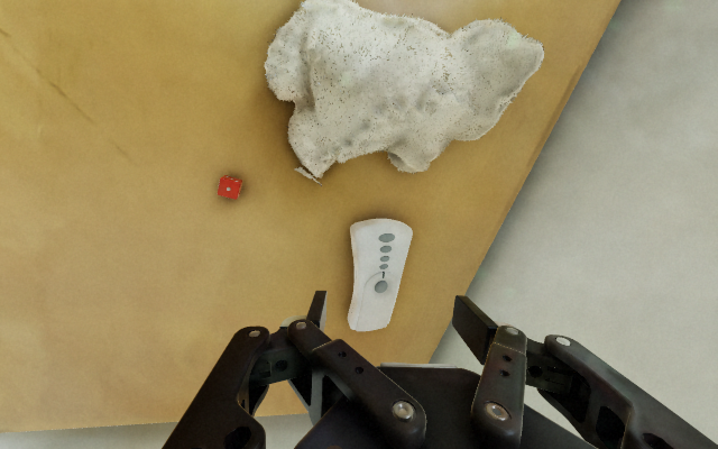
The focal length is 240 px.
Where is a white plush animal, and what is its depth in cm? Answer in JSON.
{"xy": [415, 107], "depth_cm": 14.5}
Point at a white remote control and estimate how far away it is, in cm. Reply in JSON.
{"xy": [393, 241], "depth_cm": 22.8}
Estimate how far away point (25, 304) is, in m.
0.19
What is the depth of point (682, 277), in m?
0.18
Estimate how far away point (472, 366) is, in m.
0.33
